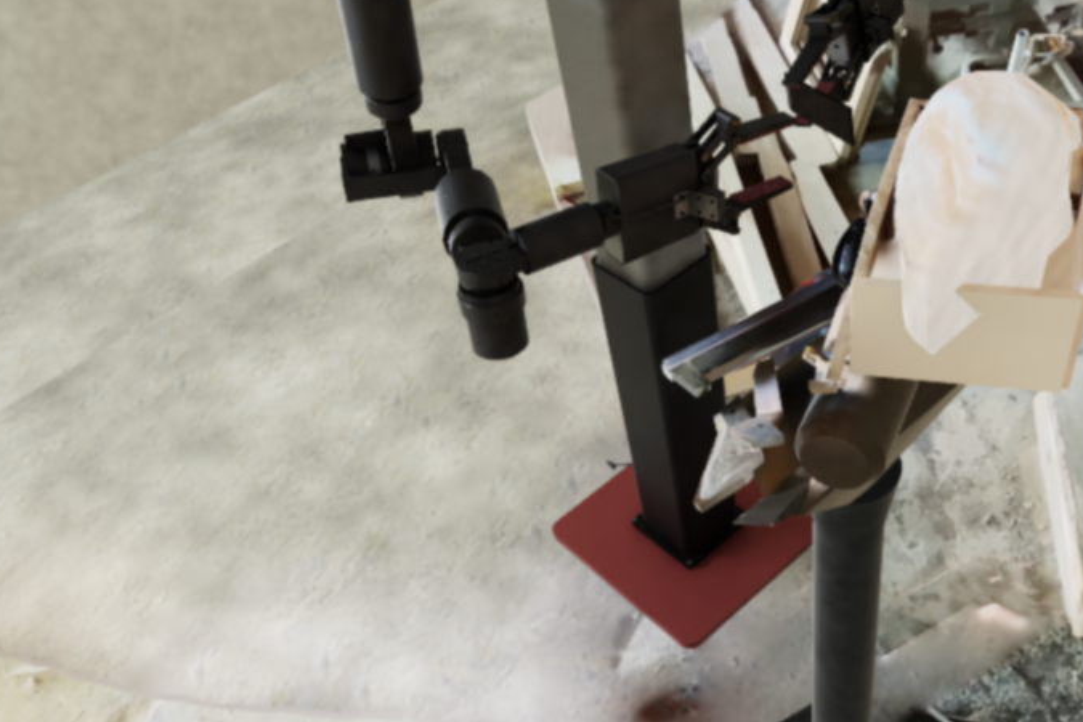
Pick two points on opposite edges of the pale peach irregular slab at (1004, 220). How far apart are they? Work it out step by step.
True span ~ 14.4 cm
Edge pixels: (895, 193), (1068, 236)
Span in pixels = sqrt((1068 - 895)**2 + (236 - 193)**2) = 178 px
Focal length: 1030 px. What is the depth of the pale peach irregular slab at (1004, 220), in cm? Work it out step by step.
Distance from the camera = focal length * true span / span in pixels = 1030 * 14.4 / 178 = 83.3 cm
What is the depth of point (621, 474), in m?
2.436
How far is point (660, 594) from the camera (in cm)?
220.0
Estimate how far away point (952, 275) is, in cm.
79.8
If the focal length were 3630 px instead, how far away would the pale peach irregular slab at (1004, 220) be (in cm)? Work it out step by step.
Distance from the camera = focal length * true span / span in pixels = 3630 * 14.4 / 178 = 293.7 cm
